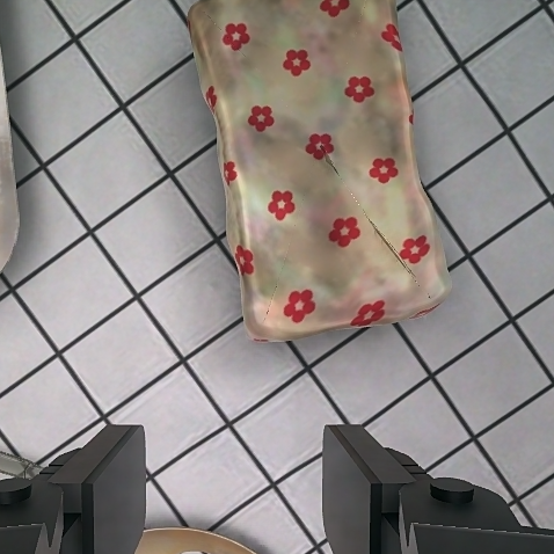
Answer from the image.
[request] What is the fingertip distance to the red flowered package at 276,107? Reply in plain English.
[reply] Straight-line range from the fingertips to the red flowered package: 0.17 meters.
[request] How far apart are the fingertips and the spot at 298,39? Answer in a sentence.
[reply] The straight-line distance between the gripper tips and the spot at 298,39 is 0.19 meters.
